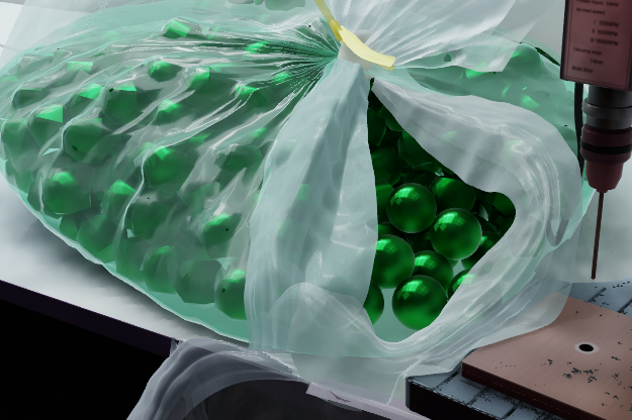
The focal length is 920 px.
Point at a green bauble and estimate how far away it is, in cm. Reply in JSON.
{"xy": [463, 233], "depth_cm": 65.4}
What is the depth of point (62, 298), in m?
0.68
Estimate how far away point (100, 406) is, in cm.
168.7
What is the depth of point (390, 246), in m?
0.63
